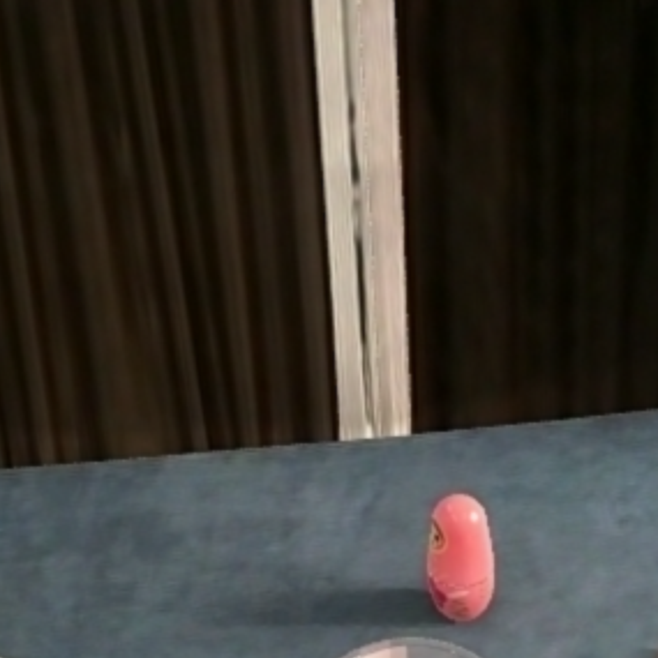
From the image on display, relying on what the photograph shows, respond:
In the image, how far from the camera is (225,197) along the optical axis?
41.07 inches

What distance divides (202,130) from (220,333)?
0.524 ft

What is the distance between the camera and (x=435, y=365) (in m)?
1.120

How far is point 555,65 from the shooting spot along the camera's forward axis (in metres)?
1.109

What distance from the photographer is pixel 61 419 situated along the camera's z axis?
1155mm

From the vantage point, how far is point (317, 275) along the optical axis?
1055 millimetres

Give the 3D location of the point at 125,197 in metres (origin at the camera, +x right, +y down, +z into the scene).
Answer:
(-0.148, -0.096, 1.058)

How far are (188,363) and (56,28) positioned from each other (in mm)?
268

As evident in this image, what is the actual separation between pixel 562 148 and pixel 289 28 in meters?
0.274

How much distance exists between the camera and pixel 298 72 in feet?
3.257

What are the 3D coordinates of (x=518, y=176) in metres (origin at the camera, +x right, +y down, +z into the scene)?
(0.148, -0.119, 1.119)

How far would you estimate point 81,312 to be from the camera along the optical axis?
110.8 centimetres

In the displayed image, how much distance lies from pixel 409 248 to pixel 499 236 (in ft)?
0.318

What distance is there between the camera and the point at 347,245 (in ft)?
3.396

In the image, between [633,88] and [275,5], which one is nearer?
[275,5]

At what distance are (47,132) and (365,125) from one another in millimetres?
235

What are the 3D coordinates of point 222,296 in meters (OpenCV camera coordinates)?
(-0.079, -0.024, 1.078)

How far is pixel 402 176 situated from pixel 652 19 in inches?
11.25

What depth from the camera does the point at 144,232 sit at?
1068 mm
